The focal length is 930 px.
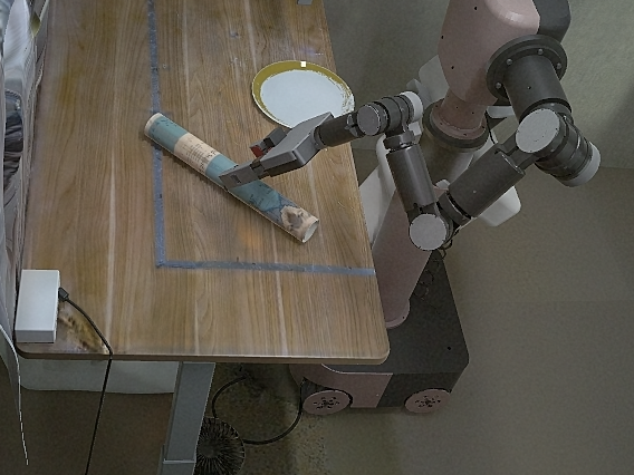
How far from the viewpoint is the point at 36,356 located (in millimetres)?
1736

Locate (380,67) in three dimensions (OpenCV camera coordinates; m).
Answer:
(0.220, -0.595, 3.232)

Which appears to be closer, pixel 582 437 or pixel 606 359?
pixel 582 437

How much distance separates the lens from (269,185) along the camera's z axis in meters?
2.121

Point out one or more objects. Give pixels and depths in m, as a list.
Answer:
- white power strip box (31, 327): 1.704 m

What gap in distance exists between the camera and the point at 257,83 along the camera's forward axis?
232.1 cm

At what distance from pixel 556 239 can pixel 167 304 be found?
1996 millimetres

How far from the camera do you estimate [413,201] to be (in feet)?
5.579

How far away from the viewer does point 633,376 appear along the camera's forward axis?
3106 mm

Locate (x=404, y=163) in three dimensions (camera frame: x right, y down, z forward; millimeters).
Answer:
(160, -136, 1692)

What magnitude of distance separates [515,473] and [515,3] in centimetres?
152.0

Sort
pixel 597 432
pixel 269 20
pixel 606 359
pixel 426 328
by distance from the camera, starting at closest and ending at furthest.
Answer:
pixel 269 20 → pixel 426 328 → pixel 597 432 → pixel 606 359

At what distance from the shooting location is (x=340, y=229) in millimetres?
2081

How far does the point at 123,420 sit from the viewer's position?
2623mm

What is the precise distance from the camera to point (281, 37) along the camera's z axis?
97.53 inches

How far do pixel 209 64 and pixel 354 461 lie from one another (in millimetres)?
1205

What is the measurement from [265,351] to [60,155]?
25.74 inches

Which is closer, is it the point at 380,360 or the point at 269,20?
the point at 380,360
